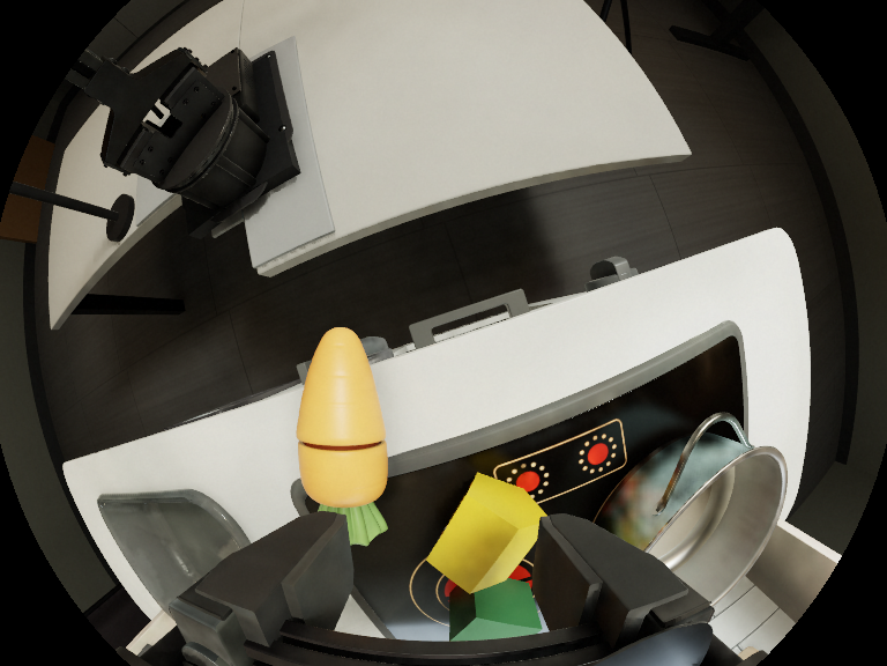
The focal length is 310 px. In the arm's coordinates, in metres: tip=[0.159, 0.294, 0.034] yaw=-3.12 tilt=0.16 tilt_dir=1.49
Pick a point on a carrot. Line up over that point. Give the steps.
Carrot: at (348, 389)
Spot straight below the gripper: (445, 458)
Offset right in the picture ≈ -0.035 m
Offset up in the picture ≈ 0.037 m
Picture right, in the arm's axes = (cos(yaw), sin(yaw)) = (cos(-3.12), sin(-3.12)) = (-1.000, -0.022)
Picture up, in the arm's axes = (-sin(yaw), cos(yaw)) = (0.022, -1.000)
Move = offset right × picture right + offset up × picture up = -0.035 × (-1.000, -0.022) + 0.037 × (0.022, -1.000) = (0.036, -0.036) m
Target = tip + move = (0.159, 0.294) + (0.036, -0.036) = (0.195, 0.258) m
Length of the move = √(0.036² + (-0.036)²) = 0.051 m
Lined up to begin with (within 0.02 m)? 0.051 ≥ 0.02, so no
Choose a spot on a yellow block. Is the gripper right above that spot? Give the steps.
Yellow block: at (499, 515)
Spot straight below the gripper: (445, 458)
Offset right in the picture ≈ 0.021 m
Offset up in the picture ≈ -0.009 m
Picture right, in the arm's axes = (cos(yaw), sin(yaw)) = (cos(-3.12), sin(-3.12)) = (-1.000, -0.022)
Picture up, in the arm's axes = (-sin(yaw), cos(yaw)) = (0.022, -1.000)
Move = offset right × picture right + offset up × picture up = 0.021 × (-1.000, -0.022) + (-0.009) × (0.022, -1.000) = (-0.021, 0.009) m
Target = tip + move = (0.159, 0.294) + (-0.021, 0.009) = (0.138, 0.303) m
Length of the move = √((-0.021)² + 0.009²) = 0.023 m
Lined up (within 0.02 m)? 0.023 ≥ 0.02, so no
